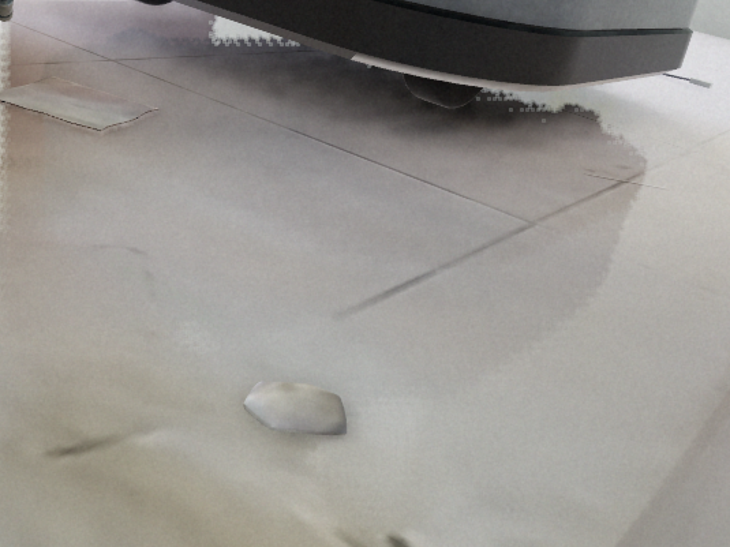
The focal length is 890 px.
[request] How big is the depth gap between pixel column 138, row 37 and pixel column 41, row 190? Measure in cm.
[reply] 40.5
[request] Who's farther from the camera here, the pale flat fragment at pixel column 324, row 411 or pixel column 606, row 302?
[reply] pixel column 606, row 302
[request] Judge whether pixel column 153, row 228 lies more than 24 cm away from the camera. True or false?
[reply] True
[request] distance camera pixel column 113, row 460
Measure in cm.
[reply] 27.7
[request] Of pixel column 220, row 295 and pixel column 175, row 85, which is a longer way from the camera?
[reply] pixel column 175, row 85
[request] In the actual world, pixel column 175, row 85 is how far from the pale flat fragment at pixel column 324, row 411? Measure in cm.
[reply] 47.9
[request] Based on this photo, what's the distance between pixel column 113, row 460 and pixel column 41, row 190? Measure in cm.
[reply] 23.4
